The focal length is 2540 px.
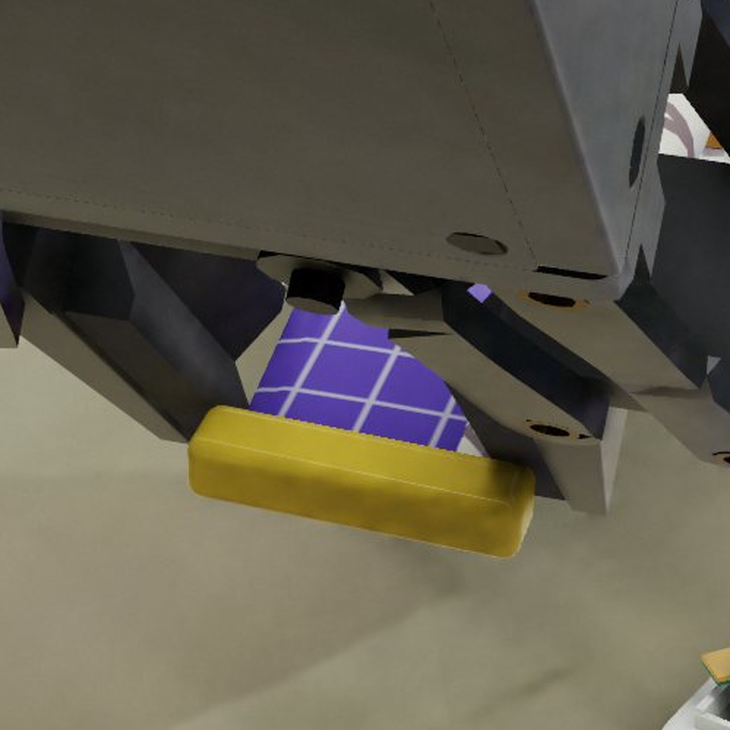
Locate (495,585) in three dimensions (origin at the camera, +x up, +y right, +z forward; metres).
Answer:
(-0.037, 0.022, 0.428)

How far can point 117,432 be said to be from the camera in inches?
18.21

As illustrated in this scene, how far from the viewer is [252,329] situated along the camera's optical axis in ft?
1.06

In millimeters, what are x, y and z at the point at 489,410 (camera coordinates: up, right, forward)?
(-4, 12, 246)

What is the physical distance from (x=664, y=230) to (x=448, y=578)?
0.19 meters

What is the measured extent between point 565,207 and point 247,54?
0.087ft

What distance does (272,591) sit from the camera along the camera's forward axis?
0.42m

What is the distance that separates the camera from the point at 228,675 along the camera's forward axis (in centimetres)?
40.7

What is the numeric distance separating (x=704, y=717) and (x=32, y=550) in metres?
0.12

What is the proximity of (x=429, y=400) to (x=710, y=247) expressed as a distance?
7.0cm

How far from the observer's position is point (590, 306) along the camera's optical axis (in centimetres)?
20.4

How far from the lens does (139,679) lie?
40.5 cm

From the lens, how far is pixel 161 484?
44.9 cm

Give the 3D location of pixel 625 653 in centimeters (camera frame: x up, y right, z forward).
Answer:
(-4.7, 4.3, 41.3)

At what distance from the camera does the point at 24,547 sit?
43.3 cm

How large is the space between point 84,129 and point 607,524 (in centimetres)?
27.8

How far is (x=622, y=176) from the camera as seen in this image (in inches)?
6.90
